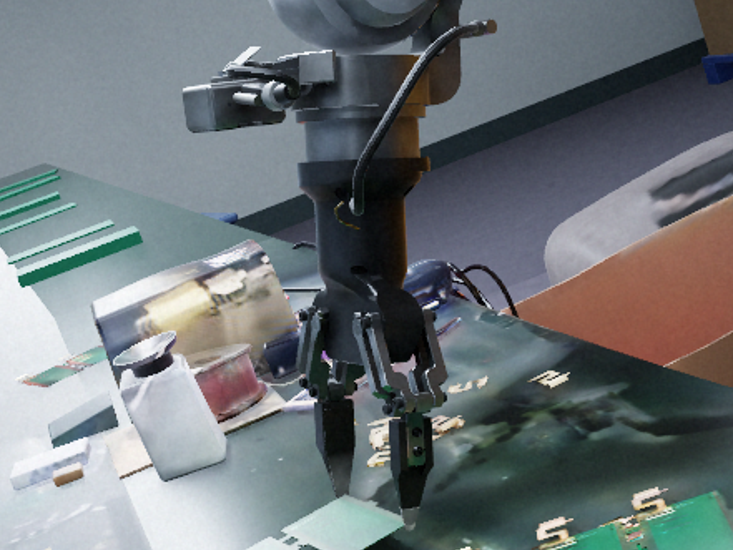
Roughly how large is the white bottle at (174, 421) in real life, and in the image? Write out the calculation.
Physical size ~ 7.6 cm
Edges: (153, 375), (197, 469)
Apparent size = sqrt((197 - 153)**2 + (469 - 375)**2) = 104 px
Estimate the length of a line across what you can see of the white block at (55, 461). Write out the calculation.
Physical size ~ 6.6 cm
Edges: (10, 479), (91, 448)
Apparent size = sqrt((91 - 10)**2 + (479 - 448)**2) = 87 px
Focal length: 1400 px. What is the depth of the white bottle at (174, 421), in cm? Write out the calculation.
Depth = focal length * physical size / apparent size = 1400 * 7.6 / 104 = 102.3 cm
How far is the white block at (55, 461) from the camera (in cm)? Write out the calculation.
Depth = focal length * physical size / apparent size = 1400 * 6.6 / 87 = 106.2 cm
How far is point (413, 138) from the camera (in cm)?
75.4
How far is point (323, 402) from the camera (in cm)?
80.6
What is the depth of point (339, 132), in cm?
73.7
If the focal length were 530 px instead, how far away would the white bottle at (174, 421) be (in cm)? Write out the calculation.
Depth = focal length * physical size / apparent size = 530 * 7.6 / 104 = 38.7 cm
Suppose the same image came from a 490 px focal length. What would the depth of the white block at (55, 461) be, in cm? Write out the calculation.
Depth = focal length * physical size / apparent size = 490 * 6.6 / 87 = 37.2 cm
